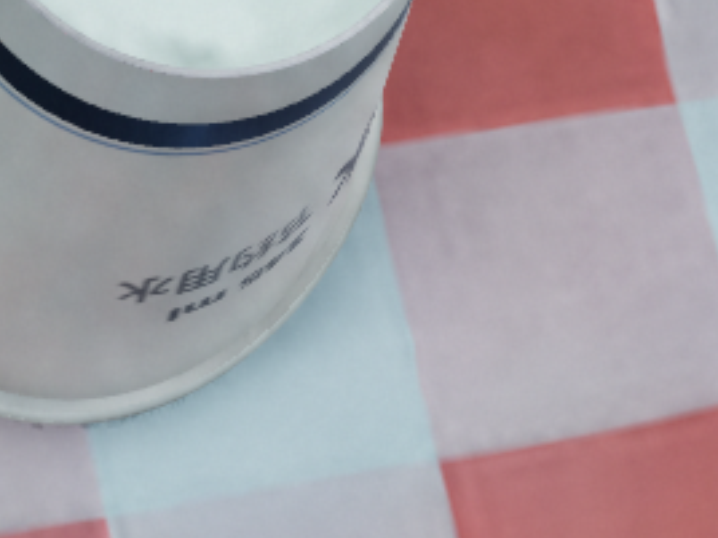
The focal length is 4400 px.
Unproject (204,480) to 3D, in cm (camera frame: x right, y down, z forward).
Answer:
(-1.8, 2.5, 52.1)

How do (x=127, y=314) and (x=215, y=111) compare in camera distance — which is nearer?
(x=215, y=111)

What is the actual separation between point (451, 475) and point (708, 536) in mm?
32

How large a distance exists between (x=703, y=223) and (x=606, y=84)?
0.070 ft

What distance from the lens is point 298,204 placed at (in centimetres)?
49.1

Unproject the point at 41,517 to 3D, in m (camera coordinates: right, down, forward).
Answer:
(-0.037, 0.029, 0.516)

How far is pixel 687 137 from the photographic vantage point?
1.799 ft

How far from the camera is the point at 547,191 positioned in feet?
1.78

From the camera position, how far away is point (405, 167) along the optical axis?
540mm

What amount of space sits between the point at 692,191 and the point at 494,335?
0.03 m

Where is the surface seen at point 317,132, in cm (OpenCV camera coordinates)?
(-0.4, -1.5, 47.1)

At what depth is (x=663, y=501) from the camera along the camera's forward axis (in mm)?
530

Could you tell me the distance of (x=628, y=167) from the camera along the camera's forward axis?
54.5cm

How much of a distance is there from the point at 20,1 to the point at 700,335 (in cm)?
12.6

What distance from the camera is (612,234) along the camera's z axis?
0.54 meters

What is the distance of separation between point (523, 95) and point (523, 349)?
0.109ft

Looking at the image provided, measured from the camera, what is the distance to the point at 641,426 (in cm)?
53.3

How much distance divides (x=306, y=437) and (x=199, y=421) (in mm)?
13

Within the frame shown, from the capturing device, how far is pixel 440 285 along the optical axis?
0.54 m
